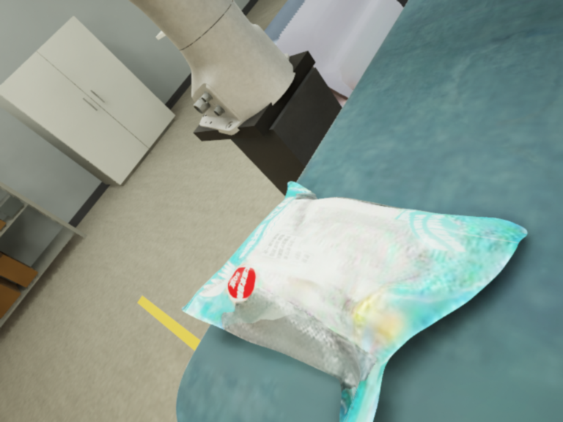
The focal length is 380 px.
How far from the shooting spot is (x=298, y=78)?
0.624 metres

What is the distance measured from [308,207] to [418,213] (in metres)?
0.096

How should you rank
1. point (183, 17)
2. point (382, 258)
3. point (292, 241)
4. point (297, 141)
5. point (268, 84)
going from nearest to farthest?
point (382, 258)
point (292, 241)
point (183, 17)
point (268, 84)
point (297, 141)

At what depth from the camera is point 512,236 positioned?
0.808 feet

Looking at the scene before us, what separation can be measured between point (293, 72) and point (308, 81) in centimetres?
2.9

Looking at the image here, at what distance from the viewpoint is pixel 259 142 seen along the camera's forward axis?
651mm

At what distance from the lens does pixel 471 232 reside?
0.256m

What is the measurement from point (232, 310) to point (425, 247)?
0.164m

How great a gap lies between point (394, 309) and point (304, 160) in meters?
0.427

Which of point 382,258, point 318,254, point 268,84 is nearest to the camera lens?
point 382,258

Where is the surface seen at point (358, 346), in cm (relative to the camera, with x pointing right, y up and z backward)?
(5.0, -8.7, -24.3)

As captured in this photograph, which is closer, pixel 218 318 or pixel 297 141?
pixel 218 318

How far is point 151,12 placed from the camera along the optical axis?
20.42 inches

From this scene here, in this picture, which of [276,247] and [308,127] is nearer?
[276,247]

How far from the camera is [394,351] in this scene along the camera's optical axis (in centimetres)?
23.6

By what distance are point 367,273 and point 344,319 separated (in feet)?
0.120

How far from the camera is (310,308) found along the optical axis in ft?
0.916

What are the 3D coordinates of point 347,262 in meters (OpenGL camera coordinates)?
(0.049, -0.038, -0.281)

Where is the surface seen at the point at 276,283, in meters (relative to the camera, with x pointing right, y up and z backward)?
(-0.004, -0.058, -0.302)

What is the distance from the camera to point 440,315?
236mm

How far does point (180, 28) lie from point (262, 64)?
0.125 m

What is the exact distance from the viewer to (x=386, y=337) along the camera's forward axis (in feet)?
0.780

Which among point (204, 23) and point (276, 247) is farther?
point (204, 23)
